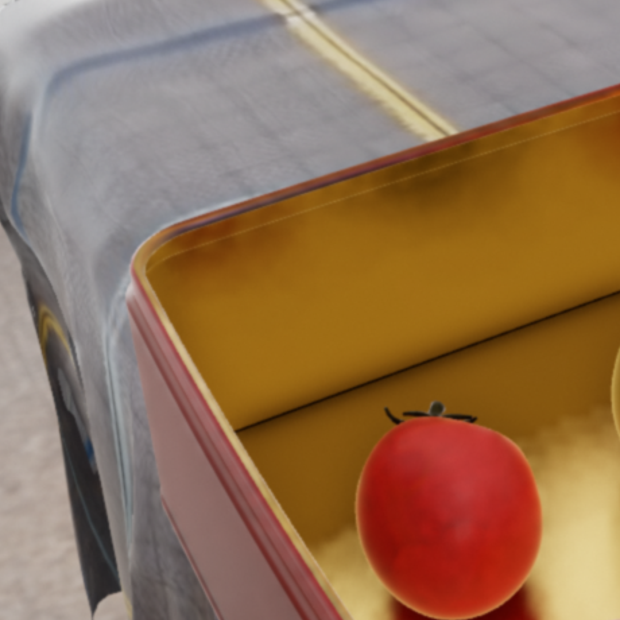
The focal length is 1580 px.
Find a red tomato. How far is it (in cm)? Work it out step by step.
Pixel: (433, 469)
Opposite edges: (415, 611), (481, 425)
Size in pixels = √((481 − 415)² + (611 − 425)²) = 197 px
Real size ≈ 3.1 cm
Distance from the camera = focal length × real size ÷ size in pixels = 1580 × 3.1 ÷ 197 = 24.9 cm
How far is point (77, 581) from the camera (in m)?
1.173
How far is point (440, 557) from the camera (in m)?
0.246
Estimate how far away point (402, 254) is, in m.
0.307
